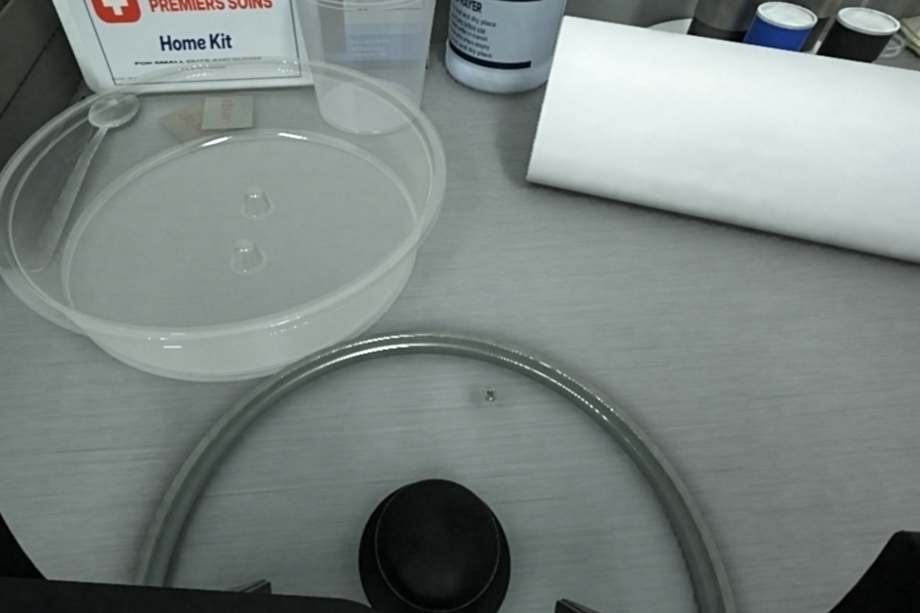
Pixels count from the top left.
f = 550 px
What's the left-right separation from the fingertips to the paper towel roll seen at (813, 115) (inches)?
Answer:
9.0in to the right.
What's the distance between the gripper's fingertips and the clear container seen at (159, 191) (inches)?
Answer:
13.7in.
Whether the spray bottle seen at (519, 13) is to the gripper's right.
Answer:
Yes.
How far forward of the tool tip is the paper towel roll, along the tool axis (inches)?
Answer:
9.5in.
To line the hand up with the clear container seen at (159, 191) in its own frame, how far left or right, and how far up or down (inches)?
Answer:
7.6in to the left / 2.2in up.
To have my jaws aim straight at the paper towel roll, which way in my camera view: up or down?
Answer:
Up.
